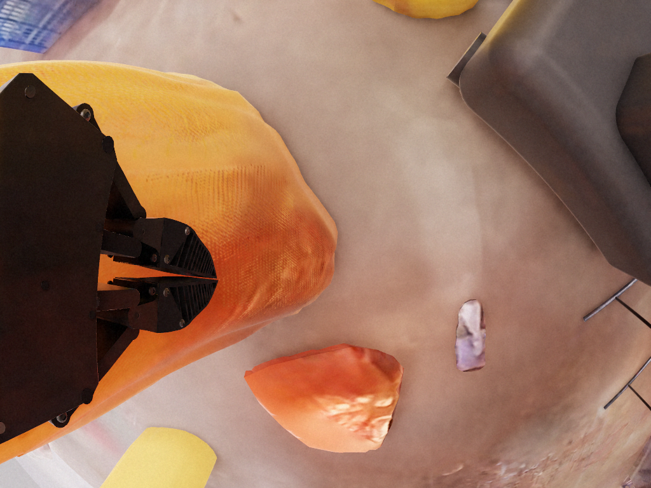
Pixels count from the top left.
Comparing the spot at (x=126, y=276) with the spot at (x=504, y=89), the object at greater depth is the spot at (x=504, y=89).
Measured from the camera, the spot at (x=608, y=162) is 0.217m away.
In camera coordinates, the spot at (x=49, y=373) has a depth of 0.046m.
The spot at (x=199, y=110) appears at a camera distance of 0.250m.
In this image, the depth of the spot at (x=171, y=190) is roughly 0.181m.
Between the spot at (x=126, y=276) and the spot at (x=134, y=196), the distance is 0.069m.
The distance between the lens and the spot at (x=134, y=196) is 0.100m.
